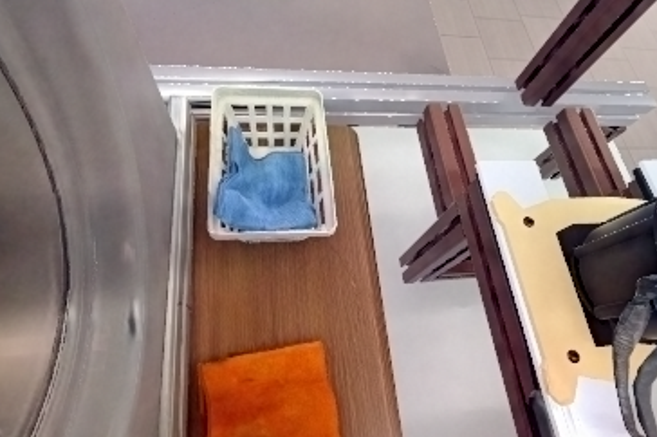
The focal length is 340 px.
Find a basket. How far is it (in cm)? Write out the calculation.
Pixel: (246, 94)
Endpoints: (209, 164), (330, 164)
Size in the image = 330 − 209 = 121 px
Actual size ≈ 10.2 cm
Depth = focal length × actual size ÷ size in the image = 340 × 10.2 ÷ 121 = 28.7 cm
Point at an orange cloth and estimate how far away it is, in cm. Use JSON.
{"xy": [255, 412], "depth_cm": 26.2}
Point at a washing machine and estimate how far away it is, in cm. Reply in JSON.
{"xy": [105, 109], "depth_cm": 18.5}
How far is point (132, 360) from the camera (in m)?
0.201
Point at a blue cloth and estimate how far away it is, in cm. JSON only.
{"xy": [277, 179], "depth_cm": 33.3}
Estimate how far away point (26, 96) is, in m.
0.162
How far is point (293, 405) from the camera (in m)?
0.264
